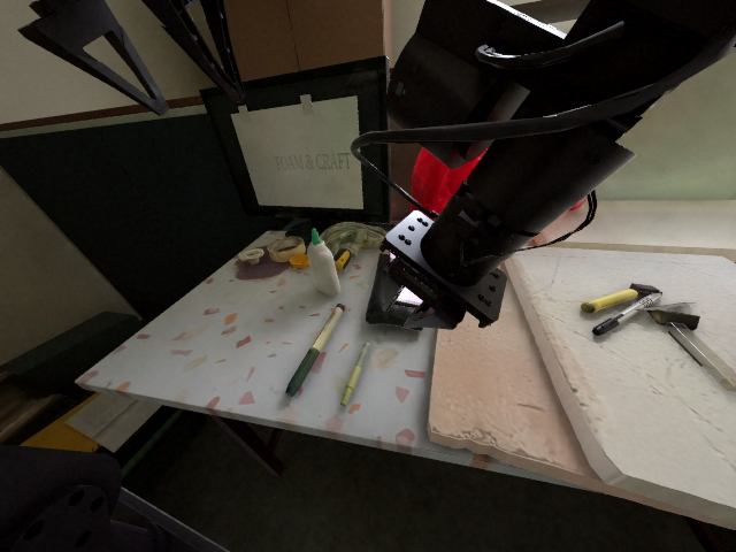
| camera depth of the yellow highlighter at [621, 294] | 0.28 metres. |
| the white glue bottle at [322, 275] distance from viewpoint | 0.40 metres. |
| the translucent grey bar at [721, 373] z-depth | 0.20 metres. |
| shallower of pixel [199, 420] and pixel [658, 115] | Pixel [658, 115]. |
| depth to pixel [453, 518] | 0.63 metres. |
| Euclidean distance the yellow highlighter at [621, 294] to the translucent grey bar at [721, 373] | 0.10 metres. |
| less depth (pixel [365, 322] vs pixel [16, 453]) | Pixel [16, 453]. |
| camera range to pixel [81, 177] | 0.85 metres. |
